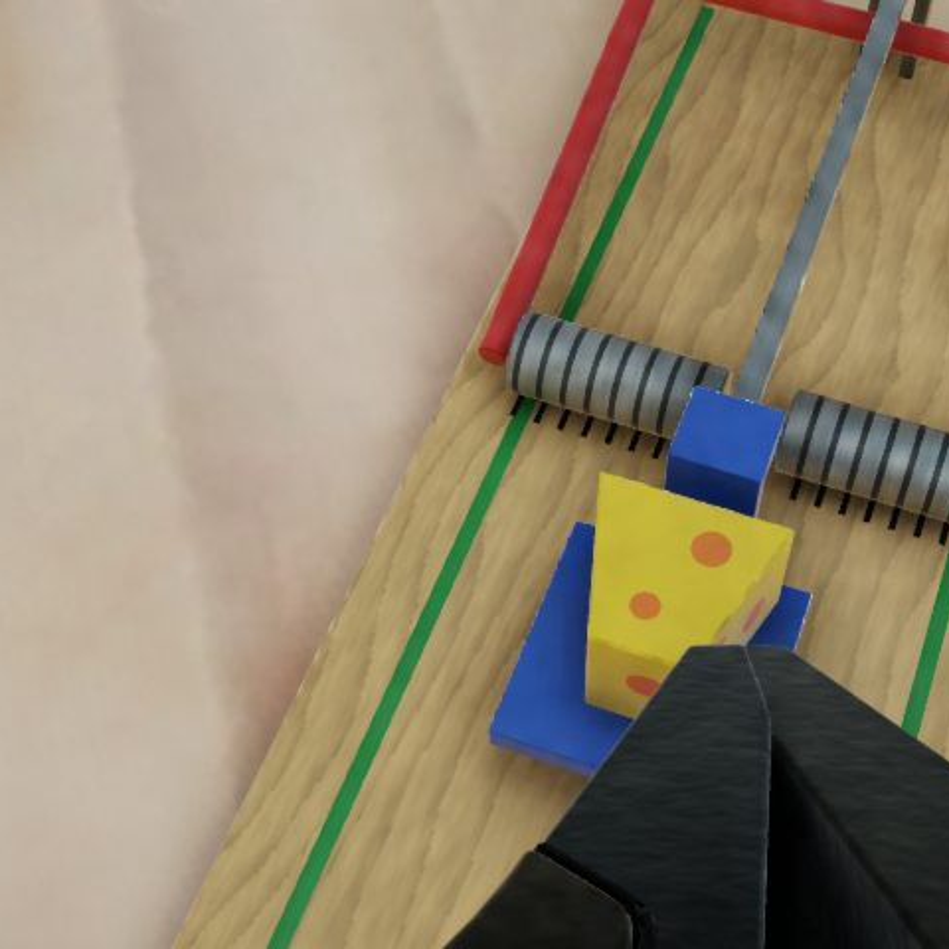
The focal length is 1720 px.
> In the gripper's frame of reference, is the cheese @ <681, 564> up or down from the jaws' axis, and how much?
down by 0.4 inches
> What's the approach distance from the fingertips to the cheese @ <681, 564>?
2.0 inches
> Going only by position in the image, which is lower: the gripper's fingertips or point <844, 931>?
point <844, 931>
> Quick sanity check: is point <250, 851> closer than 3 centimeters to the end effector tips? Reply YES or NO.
NO
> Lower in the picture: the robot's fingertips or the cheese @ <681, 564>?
the robot's fingertips
